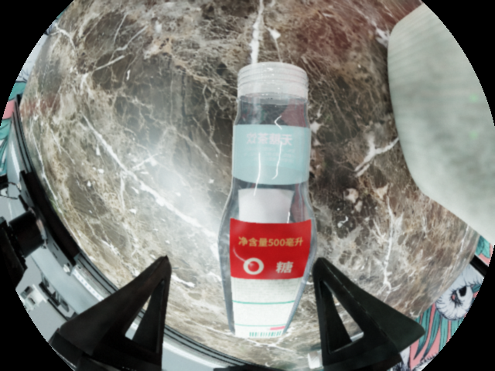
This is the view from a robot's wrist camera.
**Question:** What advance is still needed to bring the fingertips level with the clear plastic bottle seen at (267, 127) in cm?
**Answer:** ~0.9 centimeters

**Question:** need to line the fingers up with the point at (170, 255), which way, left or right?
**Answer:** left

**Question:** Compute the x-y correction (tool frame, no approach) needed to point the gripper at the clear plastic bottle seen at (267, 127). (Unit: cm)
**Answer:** right: 1.2 centimeters, up: 8.0 centimeters

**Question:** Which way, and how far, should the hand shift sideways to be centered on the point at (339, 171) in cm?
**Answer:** right: 7.8 centimeters

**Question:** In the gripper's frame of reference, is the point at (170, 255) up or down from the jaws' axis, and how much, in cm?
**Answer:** down: 4.3 centimeters

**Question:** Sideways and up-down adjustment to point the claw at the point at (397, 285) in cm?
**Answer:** right: 24.0 centimeters, down: 12.9 centimeters

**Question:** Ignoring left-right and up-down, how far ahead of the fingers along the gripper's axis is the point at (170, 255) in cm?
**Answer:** ~4.3 centimeters

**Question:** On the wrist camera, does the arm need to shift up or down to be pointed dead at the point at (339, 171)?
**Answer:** up

